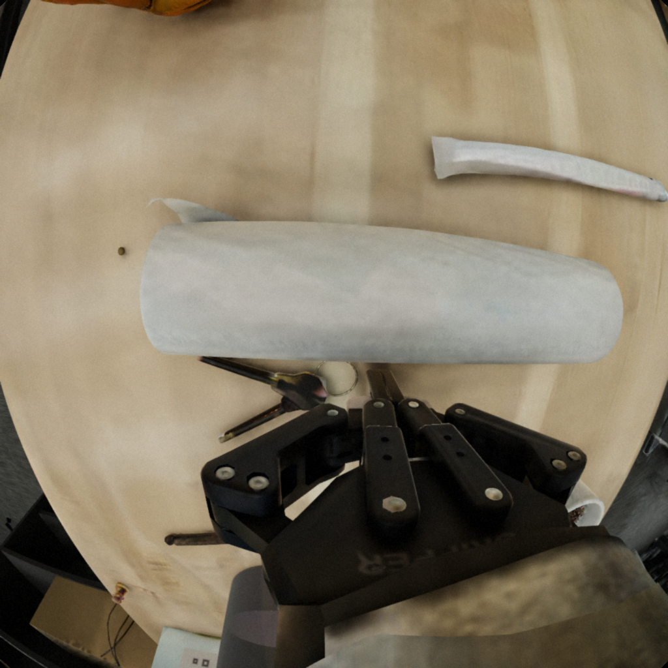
I'd like the distance from the camera to the white paper roll located at [440, 278]. (Unit: centimetres) Return JSON.
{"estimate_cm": 10.2}
In this picture, how far from the camera is the long white rod located at [520, 159] in centimetres? Return JSON.
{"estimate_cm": 12.5}
Estimate, in the real 3D scene, the distance from the long white rod located at [520, 159] to the white paper roll located at [440, 278]. (Unit: centimetres) Return JSON.
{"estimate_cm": 9.2}
the depth at the surface at [611, 231] in centimetres? Return JSON.
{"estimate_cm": 14.7}
